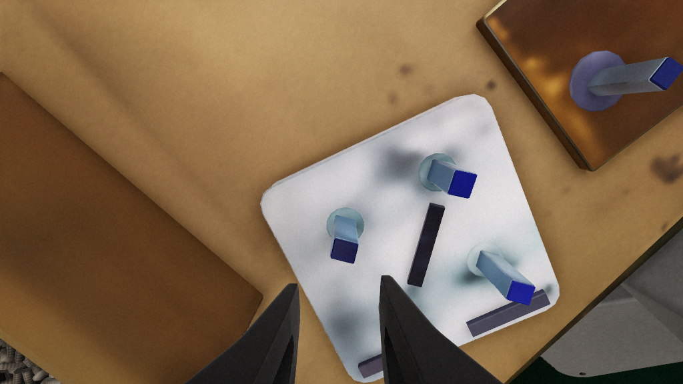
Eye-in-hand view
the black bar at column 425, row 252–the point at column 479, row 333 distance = 64 mm
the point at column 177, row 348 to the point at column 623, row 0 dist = 293 mm
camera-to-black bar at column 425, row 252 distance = 213 mm
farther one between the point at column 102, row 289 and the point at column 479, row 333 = the point at column 479, row 333
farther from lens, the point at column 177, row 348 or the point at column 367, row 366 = the point at column 367, row 366
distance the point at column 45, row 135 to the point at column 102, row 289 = 102 mm
